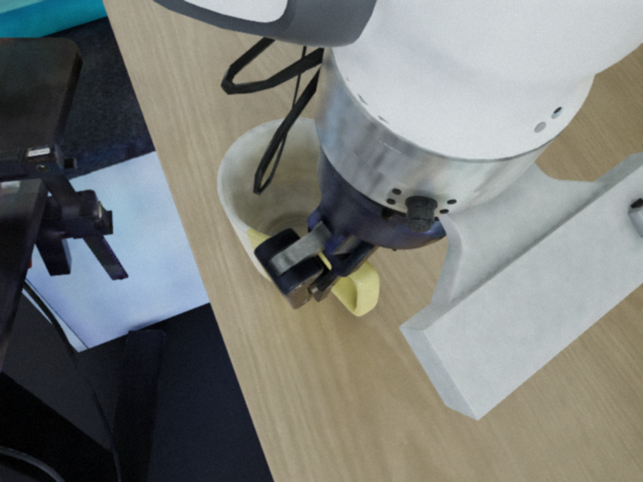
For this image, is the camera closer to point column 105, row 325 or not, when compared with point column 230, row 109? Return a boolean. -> false
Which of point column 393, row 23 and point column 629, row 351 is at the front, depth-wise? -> point column 393, row 23
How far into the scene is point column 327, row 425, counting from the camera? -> 0.446 m
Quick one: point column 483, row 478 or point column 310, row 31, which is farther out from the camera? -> point column 483, row 478
